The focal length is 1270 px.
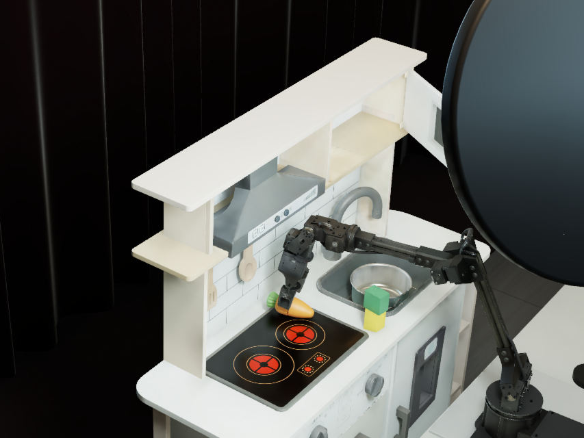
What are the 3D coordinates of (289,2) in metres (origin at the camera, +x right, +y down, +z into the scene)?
(-0.007, -0.590, 3.468)

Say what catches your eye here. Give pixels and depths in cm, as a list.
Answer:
- green block (380,298): 230.7 cm
- tap spout (349,196): 249.8 cm
- wooden spoon (250,269): 231.6 cm
- orange carrot (301,312): 235.3 cm

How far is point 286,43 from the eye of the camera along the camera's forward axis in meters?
3.510

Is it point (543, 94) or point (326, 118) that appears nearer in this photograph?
point (543, 94)

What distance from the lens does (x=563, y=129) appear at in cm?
119.9

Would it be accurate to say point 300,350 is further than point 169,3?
No

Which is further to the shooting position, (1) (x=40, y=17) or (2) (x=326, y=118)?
(1) (x=40, y=17)

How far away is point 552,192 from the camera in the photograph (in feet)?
3.968

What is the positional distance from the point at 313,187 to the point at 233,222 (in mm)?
201

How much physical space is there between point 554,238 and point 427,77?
2739 millimetres

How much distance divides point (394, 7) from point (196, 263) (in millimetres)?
1886

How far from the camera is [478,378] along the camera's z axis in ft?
7.985

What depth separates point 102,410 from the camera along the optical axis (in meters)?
2.962

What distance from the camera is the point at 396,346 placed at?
236.2 centimetres

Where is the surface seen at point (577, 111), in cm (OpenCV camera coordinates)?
(26.9, -10.1, 120.0)

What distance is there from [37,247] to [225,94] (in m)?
0.719

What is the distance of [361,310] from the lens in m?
2.405

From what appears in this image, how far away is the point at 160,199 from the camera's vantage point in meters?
1.966
